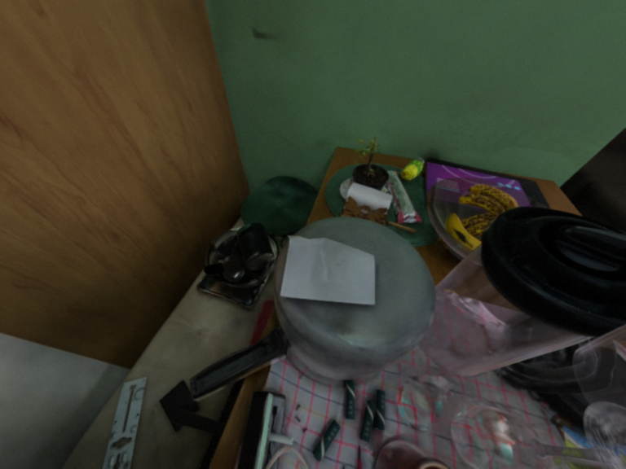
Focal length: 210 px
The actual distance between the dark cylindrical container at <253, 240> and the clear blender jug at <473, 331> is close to 58.3 centimetres.
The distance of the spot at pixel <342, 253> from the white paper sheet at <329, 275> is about 3.3 centimetres.
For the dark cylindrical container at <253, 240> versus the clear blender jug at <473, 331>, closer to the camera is the clear blender jug.
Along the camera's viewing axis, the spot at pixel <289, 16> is 62.3 centimetres out.
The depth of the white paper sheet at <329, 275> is 26.6 centimetres.
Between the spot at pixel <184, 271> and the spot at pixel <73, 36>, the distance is 66.4 centimetres.
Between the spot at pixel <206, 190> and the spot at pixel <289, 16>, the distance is 61.8 centimetres.
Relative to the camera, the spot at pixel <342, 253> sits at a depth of 27.5 centimetres.
